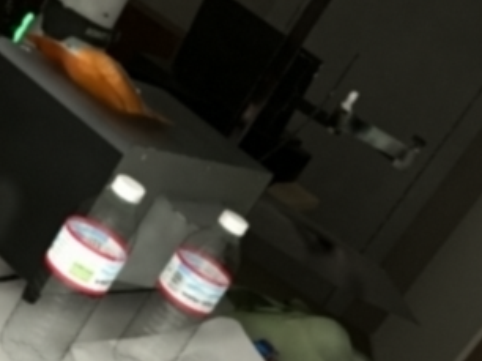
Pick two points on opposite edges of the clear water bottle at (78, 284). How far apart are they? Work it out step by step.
Actual size ≈ 6.1 cm
Edges: (42, 261), (100, 298)
Apparent size = √((100 − 42)² + (298 − 261)²) = 69 px
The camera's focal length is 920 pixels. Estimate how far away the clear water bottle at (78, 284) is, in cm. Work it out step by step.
Distance = focal length × actual size ÷ apparent size = 920 × 6.1 ÷ 69 = 81.3 cm
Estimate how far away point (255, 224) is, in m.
1.773
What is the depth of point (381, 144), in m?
1.442
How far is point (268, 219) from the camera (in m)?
1.764
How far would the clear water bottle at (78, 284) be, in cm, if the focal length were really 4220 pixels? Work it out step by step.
Distance = focal length × actual size ÷ apparent size = 4220 × 6.1 ÷ 69 = 373.1 cm
